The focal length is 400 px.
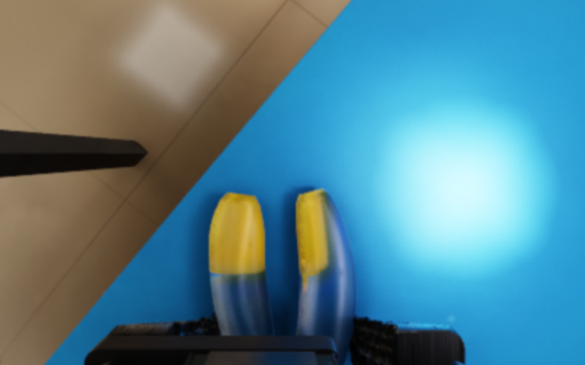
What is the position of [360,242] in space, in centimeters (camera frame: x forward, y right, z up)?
(20.0, 3.3, -2.9)

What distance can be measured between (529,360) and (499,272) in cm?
4.6

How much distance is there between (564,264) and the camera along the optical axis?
20.0cm

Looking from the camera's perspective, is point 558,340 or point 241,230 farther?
point 558,340

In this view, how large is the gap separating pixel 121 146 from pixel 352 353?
73.1cm

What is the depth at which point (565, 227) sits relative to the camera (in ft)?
0.652

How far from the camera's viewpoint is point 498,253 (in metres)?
0.200

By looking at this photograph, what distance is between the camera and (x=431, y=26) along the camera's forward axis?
0.627 feet

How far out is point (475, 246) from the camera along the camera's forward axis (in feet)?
0.655

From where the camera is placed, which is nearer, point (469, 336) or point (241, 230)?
point (241, 230)

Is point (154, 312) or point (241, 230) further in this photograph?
point (154, 312)

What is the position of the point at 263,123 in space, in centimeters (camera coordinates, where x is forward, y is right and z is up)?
(19.5, -1.5, 2.9)

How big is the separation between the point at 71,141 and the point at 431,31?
1.987 feet

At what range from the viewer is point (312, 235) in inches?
7.19

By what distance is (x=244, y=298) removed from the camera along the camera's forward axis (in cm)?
18.3

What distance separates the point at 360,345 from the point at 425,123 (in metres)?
0.106

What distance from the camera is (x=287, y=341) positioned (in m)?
0.119
